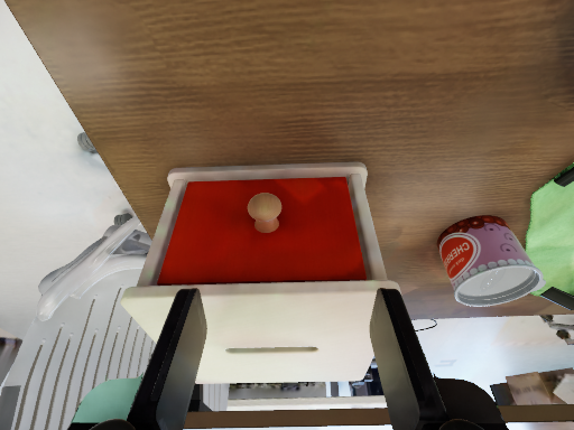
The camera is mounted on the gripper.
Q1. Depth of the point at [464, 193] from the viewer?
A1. about 10.1 in

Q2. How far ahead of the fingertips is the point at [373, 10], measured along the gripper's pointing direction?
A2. about 4.6 in

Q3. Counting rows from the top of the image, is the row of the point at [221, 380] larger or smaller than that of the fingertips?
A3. larger

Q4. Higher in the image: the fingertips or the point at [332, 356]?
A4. the fingertips

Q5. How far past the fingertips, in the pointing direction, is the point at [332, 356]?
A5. about 2.5 in

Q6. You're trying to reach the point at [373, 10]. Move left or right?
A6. right

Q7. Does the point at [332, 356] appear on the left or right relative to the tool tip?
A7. right

